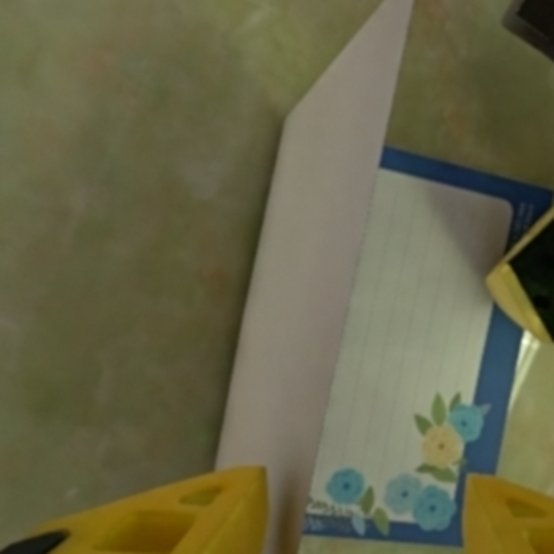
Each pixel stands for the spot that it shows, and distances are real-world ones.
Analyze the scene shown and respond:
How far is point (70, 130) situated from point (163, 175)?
37 millimetres

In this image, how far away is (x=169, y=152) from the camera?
0.198m

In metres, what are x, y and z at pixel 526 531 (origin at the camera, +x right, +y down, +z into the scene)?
(0.036, 0.036, 0.061)

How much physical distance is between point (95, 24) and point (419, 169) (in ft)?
0.449

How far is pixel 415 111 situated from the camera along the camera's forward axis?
0.193 metres

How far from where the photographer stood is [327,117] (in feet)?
0.388

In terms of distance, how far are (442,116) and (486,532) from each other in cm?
17.2

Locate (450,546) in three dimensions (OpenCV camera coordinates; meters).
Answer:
(0.082, 0.122, 0.205)

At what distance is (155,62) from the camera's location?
196 millimetres

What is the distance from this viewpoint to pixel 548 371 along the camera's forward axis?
198 millimetres

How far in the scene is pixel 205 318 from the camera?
0.201 meters

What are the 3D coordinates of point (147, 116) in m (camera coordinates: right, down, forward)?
(-0.046, -0.063, 0.197)

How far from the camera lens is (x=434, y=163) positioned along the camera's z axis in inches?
7.57

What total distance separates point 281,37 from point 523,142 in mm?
113

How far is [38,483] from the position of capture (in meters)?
0.207

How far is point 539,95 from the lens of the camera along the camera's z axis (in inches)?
7.51
